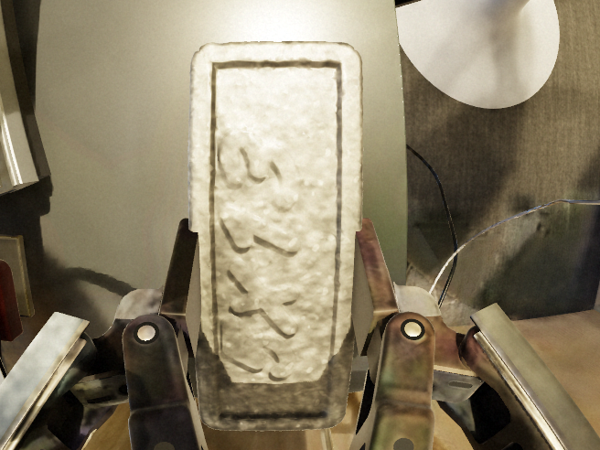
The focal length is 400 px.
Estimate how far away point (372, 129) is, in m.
0.15
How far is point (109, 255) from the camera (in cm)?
15.3
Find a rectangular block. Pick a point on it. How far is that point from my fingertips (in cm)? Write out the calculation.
Where the fingertips would meet: pixel (274, 235), depth ≈ 12.8 cm
Rectangular block: pixel (263, 199), depth ≈ 11.4 cm
Ahead = object depth - fingertip depth = 11.4 - 12.8 = -1.4 cm
Right of the fingertips ≈ -0.3 cm
Down from the fingertips ≈ -1.2 cm
Total distance = √(ahead² + right² + down²) = √((-1.4)² + (-0.3)² + (-1.2)²) = 1.9 cm
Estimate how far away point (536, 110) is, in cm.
89.7
